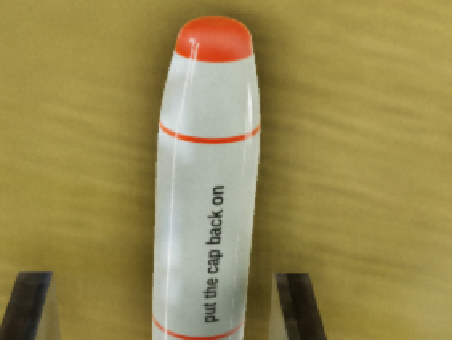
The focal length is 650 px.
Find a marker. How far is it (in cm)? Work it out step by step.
Location: (191, 239)
Opposite edges: (155, 198), (254, 202)
Span in the image = √((254 - 155)² + (202 - 198)²) = 99 px
Actual span ≈ 2.0 cm
Depth = focal length × actual span / span in the image = 650 × 2.0 / 99 = 13.1 cm
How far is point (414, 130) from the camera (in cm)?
13.5
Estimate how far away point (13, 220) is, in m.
0.149
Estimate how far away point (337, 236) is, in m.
0.151
